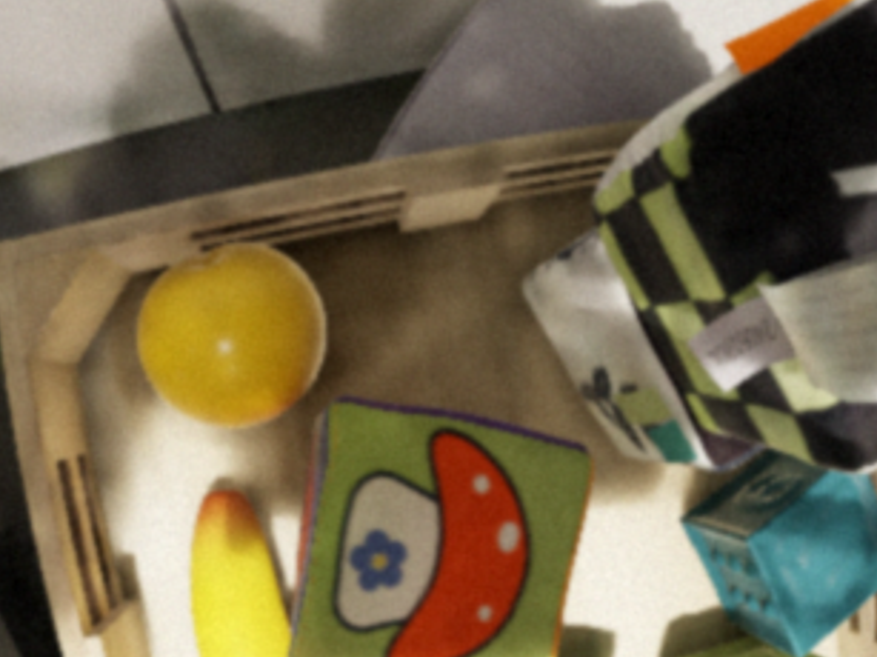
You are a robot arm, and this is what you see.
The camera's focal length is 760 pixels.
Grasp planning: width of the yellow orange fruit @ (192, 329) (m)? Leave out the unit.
0.060
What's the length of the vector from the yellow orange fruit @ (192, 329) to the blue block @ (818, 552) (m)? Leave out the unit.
0.219
